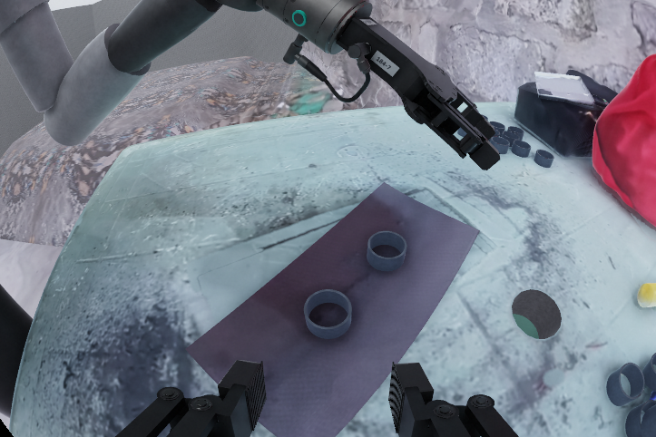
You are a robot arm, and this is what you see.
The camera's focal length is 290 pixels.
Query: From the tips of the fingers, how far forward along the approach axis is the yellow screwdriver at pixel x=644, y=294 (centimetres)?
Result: 5.8
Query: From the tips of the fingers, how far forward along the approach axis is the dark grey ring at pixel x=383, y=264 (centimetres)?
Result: 12.3
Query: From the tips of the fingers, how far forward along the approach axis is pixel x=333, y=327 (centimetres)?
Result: 7.6
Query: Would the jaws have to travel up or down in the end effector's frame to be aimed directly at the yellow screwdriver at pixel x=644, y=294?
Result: down
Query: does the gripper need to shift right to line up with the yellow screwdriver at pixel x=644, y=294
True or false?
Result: true
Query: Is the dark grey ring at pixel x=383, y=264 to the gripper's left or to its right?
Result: right
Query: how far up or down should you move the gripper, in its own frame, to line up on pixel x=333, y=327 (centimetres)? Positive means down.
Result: 1.5
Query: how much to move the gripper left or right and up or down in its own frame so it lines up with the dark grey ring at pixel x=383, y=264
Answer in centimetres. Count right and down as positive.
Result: [3.5, -1.3]
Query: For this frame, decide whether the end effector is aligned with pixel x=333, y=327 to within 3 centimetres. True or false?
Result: true
